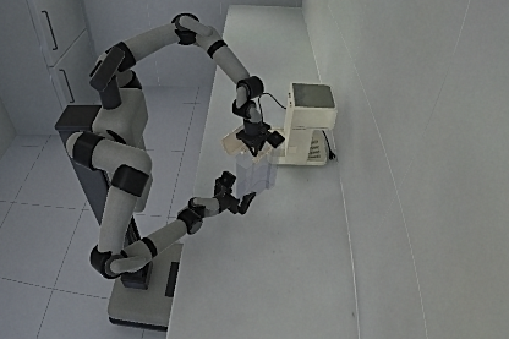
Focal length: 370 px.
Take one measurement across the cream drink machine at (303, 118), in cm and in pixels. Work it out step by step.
Actual size ≈ 32.7 cm
Edges: (293, 163), (311, 83)
Size in the image = √((311 - 293)² + (163 - 83)²) = 82 px
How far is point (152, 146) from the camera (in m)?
2.77
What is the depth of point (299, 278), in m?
1.11
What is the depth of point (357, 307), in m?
1.01
